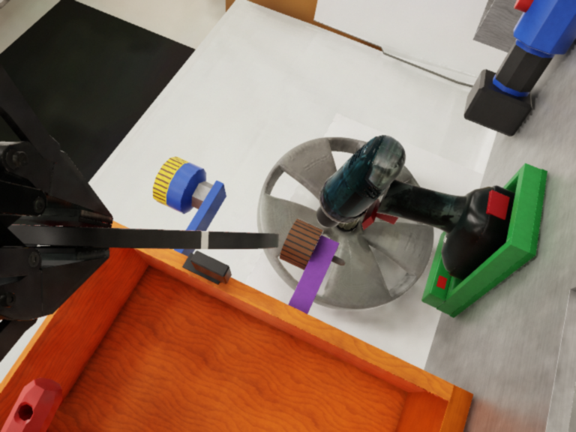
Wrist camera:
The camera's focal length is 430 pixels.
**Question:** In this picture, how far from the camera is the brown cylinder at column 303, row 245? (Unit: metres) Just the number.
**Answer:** 0.38

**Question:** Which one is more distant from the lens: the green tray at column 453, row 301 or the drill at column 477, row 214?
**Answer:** green tray

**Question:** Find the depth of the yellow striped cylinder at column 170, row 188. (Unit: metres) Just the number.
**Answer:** 0.39

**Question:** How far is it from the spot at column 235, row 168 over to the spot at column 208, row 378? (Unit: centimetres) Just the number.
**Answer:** 88

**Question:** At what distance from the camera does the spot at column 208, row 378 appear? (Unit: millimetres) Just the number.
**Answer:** 445

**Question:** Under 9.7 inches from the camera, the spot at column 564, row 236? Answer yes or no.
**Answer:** no

